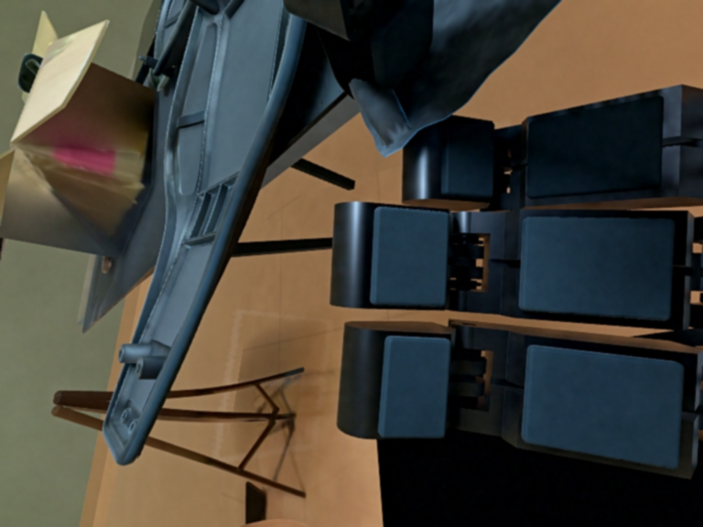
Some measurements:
The camera sees the grey plastic casing seen at (214, 188) at a depth of 22.1 centimetres.
Measured from the camera, the farther of pixel (663, 460) and the cardboard box seen at (66, 133) is the cardboard box seen at (66, 133).
Seen from the camera, pixel (572, 492) lies at a depth of 33.8 centimetres.
